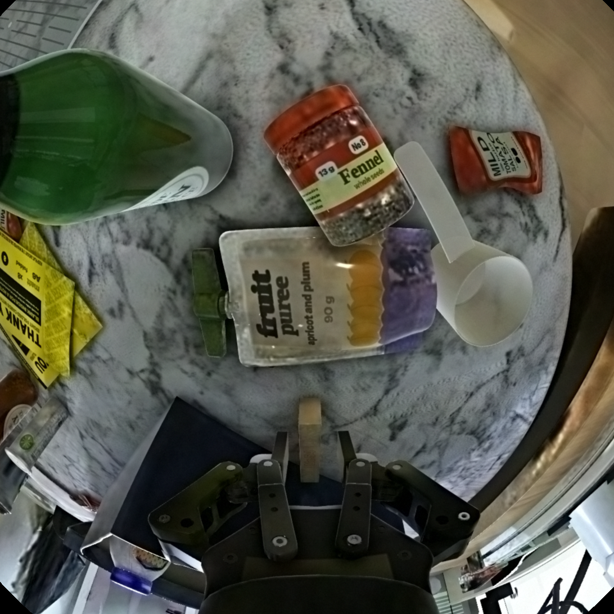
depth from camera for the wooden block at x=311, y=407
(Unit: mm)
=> Roughly 187 millimeters
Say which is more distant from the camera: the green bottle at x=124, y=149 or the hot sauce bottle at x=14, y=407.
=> The hot sauce bottle
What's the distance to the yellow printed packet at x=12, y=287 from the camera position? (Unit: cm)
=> Roughly 15.6 centimeters
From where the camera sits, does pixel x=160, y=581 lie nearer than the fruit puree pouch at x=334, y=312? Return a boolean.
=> False
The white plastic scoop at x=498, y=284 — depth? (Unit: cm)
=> Roughly 14.2 centimeters
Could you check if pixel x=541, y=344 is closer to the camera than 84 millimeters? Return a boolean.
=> False
